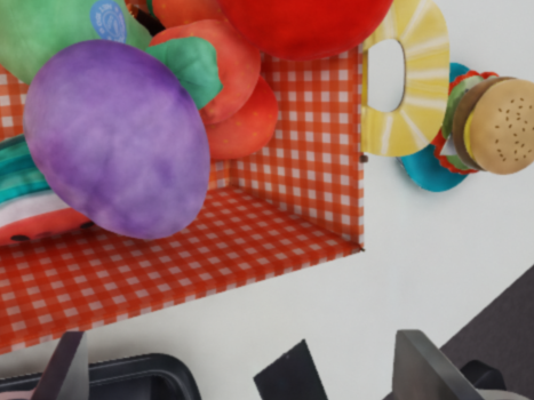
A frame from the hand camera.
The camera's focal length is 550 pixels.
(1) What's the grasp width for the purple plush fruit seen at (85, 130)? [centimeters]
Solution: 6.6 cm
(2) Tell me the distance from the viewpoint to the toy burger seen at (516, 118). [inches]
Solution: 14.5 in
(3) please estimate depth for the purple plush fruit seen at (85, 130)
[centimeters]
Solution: 19.5 cm
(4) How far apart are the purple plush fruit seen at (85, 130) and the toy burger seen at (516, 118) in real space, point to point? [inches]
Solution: 12.2 in
